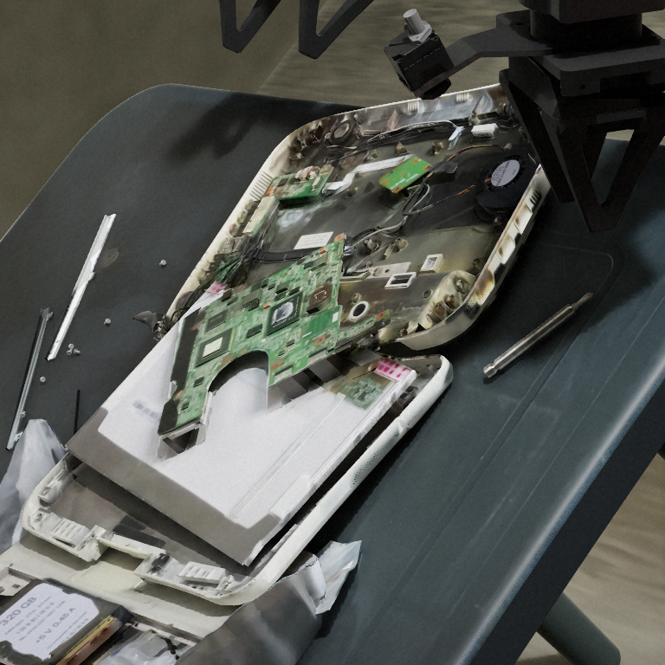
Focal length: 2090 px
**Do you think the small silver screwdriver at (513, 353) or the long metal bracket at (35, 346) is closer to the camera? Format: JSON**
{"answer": "small silver screwdriver"}

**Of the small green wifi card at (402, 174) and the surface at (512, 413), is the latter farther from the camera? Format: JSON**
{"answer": false}

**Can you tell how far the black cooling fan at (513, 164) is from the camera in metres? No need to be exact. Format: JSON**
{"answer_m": 1.3}

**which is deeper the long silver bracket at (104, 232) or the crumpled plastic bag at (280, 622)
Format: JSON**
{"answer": "long silver bracket"}

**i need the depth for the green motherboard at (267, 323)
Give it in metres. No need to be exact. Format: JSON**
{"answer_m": 1.3}

